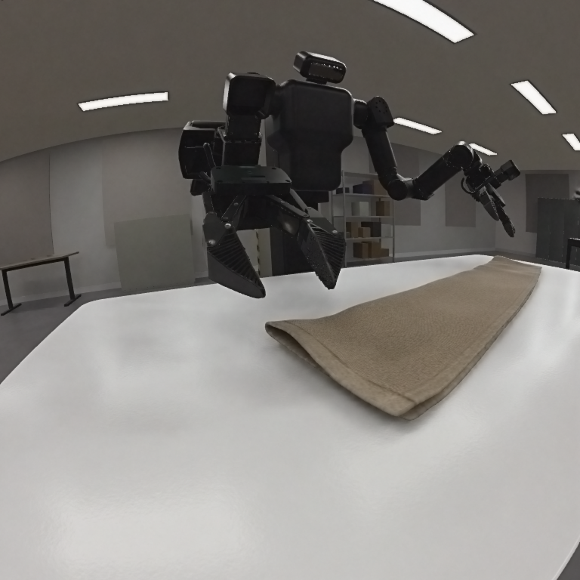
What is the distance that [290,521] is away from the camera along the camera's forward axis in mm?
89

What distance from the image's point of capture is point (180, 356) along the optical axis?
0.246 m

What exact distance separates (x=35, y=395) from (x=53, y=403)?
1.19 inches

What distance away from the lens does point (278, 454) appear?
13.0cm

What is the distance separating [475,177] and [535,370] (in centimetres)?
78.7

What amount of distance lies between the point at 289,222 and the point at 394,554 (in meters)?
0.258

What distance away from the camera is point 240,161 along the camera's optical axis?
0.974 ft

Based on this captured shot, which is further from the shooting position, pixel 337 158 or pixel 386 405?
pixel 337 158

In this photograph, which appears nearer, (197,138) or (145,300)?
(197,138)

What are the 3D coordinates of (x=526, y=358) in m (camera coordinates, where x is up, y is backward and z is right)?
(-0.060, -0.186, 0.207)

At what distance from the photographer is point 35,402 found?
14.9 cm

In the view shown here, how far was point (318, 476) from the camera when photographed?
0.373 feet

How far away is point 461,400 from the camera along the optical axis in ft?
0.506

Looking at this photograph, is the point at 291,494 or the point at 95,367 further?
the point at 95,367

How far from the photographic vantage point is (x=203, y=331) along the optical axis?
12.04 inches

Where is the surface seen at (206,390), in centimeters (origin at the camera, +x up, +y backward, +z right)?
(-7.2, -19.0, -6.0)

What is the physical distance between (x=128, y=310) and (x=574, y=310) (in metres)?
0.679
